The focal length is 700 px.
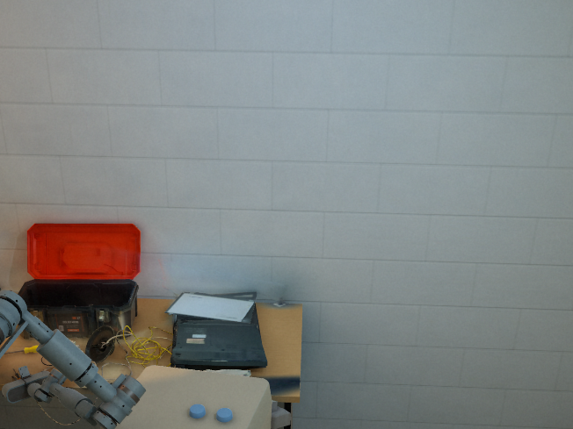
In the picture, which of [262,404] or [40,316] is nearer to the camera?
[262,404]

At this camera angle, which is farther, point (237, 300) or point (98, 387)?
point (237, 300)

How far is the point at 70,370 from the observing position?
5.734 ft

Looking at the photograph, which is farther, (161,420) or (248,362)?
(248,362)

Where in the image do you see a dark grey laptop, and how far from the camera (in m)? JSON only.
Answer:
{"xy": [209, 333], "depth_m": 2.464}

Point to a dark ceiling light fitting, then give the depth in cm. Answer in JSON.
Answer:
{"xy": [97, 343], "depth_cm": 247.1}

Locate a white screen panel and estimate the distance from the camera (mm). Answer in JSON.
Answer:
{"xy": [213, 311], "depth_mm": 2662}

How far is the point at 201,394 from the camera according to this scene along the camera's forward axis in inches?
81.93

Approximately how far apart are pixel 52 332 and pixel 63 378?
0.351m

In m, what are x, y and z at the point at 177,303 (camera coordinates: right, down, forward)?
(-0.427, 0.346, 2.721)

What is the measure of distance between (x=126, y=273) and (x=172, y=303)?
0.722ft

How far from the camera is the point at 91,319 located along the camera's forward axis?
252.2 centimetres

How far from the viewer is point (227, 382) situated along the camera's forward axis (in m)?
2.132

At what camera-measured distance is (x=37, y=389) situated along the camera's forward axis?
207.4cm

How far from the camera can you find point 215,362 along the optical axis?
2.340 m

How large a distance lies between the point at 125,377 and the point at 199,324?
2.266 ft

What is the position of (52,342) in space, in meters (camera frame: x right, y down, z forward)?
(-0.583, 0.319, 1.728)

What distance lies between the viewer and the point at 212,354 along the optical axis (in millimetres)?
2362

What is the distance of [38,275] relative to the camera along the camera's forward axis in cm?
271.7

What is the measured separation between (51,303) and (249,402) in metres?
1.062
